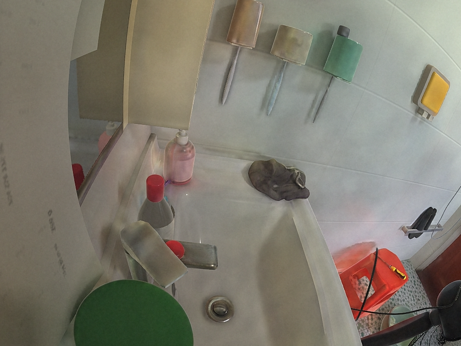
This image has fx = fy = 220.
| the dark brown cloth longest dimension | 7.6 inches |
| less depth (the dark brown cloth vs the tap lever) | the tap lever |
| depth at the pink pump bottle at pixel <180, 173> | 21.0 inches |
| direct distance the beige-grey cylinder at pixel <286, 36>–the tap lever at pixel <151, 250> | 18.7 inches |
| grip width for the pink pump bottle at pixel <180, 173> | 3.0 inches |
